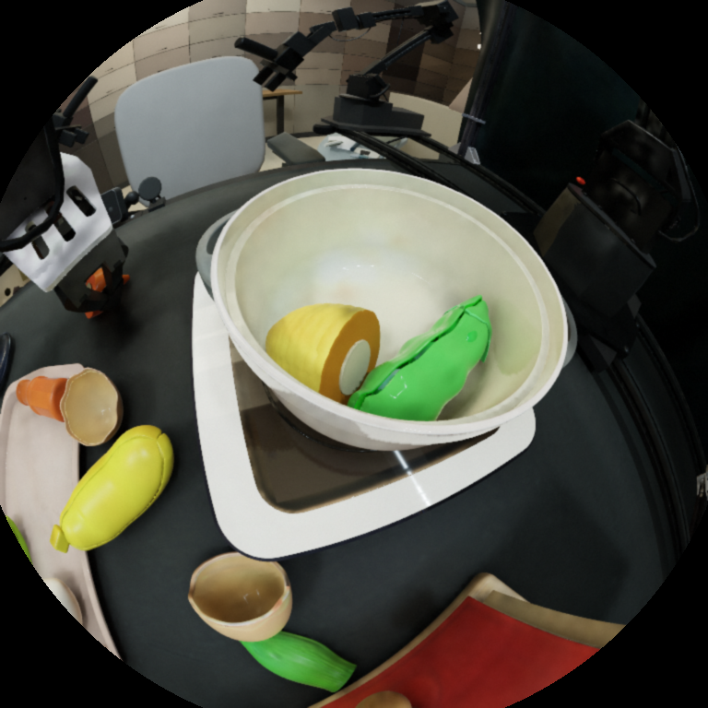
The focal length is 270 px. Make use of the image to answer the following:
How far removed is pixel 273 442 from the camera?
0.09m

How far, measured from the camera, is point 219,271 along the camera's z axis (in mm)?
62

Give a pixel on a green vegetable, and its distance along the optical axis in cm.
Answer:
(373, 380), 8.1 cm

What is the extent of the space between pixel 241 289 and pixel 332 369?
39mm

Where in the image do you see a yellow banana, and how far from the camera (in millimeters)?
(101,492), 68 millimeters

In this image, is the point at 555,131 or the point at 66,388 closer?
the point at 66,388

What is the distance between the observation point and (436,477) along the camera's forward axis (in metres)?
0.09

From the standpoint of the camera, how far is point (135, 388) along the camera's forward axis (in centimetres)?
12.7

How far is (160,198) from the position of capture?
0.773 ft

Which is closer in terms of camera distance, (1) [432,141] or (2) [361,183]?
(2) [361,183]

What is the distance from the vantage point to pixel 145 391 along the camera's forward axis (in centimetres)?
12.8

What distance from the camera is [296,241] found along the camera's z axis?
111mm

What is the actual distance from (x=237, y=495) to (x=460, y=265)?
0.14 metres

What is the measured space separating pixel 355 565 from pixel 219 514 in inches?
2.71

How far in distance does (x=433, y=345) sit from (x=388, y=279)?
0.07 meters

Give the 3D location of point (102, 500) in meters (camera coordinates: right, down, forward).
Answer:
(-0.113, 0.065, 0.067)

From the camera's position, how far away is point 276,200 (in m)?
0.09

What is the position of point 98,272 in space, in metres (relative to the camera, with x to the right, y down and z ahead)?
(-0.204, -0.065, 0.134)
